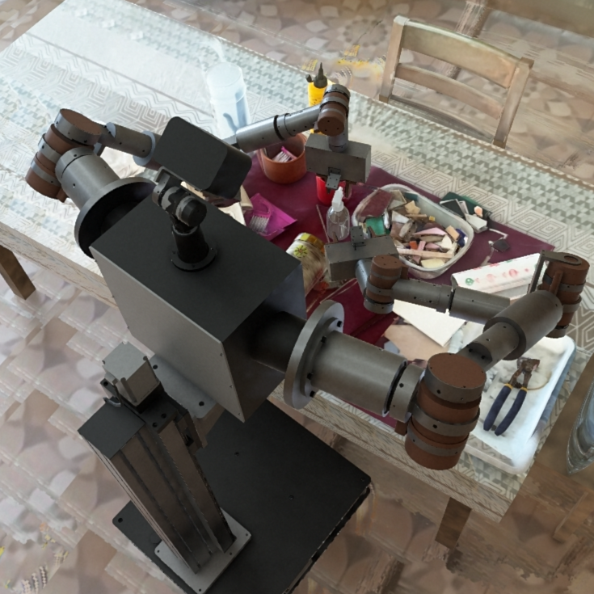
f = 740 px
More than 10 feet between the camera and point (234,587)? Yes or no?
no

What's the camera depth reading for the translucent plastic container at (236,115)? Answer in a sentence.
The depth is 6.3 feet.

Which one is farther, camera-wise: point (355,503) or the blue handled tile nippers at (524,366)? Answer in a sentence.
Point (355,503) sits farther back.

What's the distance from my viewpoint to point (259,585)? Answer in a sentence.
That's 6.0 feet.

